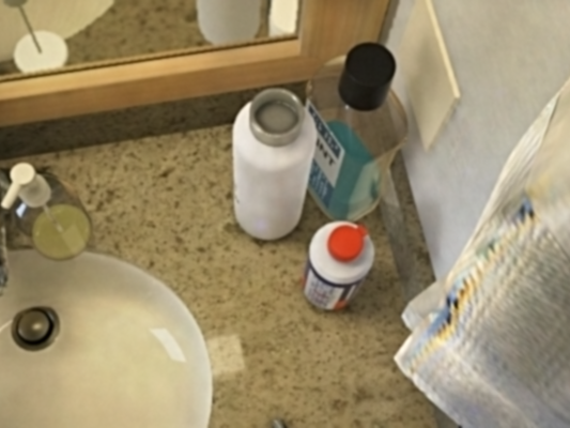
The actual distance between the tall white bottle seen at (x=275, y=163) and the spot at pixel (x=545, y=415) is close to 0.355 metres.
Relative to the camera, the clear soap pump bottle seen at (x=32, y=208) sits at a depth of 0.772 metres.
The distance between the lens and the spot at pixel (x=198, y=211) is 0.912 metres.
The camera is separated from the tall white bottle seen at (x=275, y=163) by 0.706 metres.
